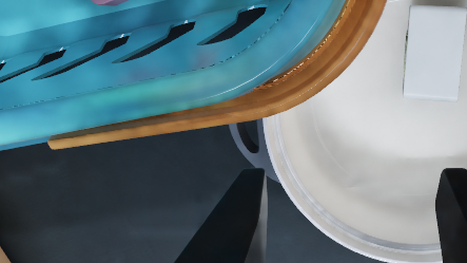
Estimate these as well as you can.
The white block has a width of 0.02 m.
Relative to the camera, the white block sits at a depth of 0.21 m.
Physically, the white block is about 0.04 m in length.
